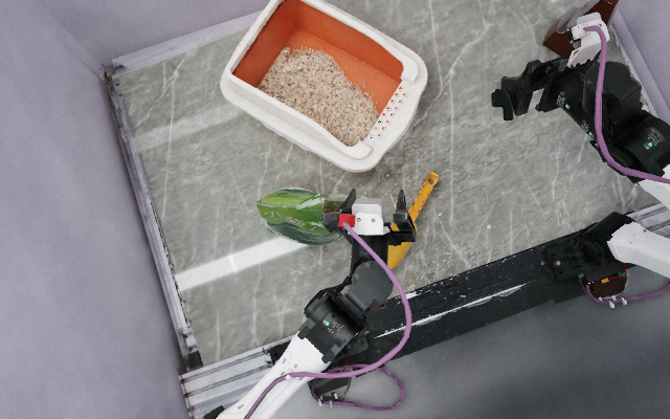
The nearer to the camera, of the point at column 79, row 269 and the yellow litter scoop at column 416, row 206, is the point at column 79, row 269.
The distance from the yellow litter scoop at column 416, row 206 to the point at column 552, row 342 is 39.6 centimetres.
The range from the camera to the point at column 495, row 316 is 118.1 centimetres.
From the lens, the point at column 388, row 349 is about 118.2 centimetres away.
